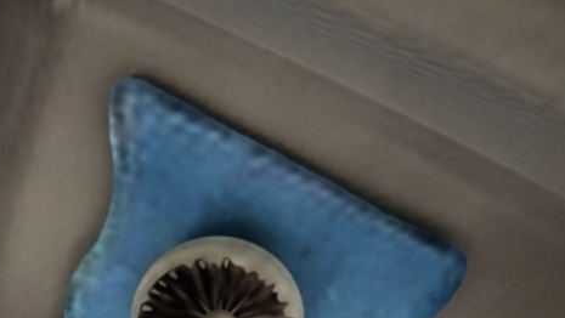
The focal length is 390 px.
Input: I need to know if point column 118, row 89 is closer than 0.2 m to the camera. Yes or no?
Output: Yes
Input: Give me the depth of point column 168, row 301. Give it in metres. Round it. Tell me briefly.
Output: 0.10 m from the camera.
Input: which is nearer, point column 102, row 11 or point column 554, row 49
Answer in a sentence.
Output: The nearer one is point column 554, row 49.
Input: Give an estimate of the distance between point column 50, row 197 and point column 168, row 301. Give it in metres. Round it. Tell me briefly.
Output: Somewhere around 0.05 m.
